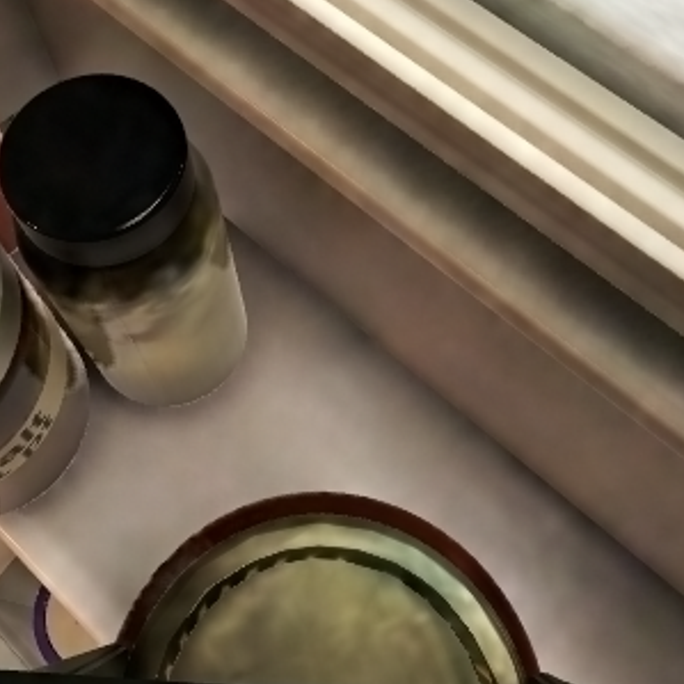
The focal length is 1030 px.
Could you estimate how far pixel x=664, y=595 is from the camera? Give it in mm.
302 mm.
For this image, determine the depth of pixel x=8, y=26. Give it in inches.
12.5 in.
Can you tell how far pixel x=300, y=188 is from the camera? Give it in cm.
26.8 cm.
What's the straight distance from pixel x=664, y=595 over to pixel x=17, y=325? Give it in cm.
19.3 cm.
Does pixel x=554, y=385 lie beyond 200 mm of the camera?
Yes.
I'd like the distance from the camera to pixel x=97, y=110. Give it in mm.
215 mm.
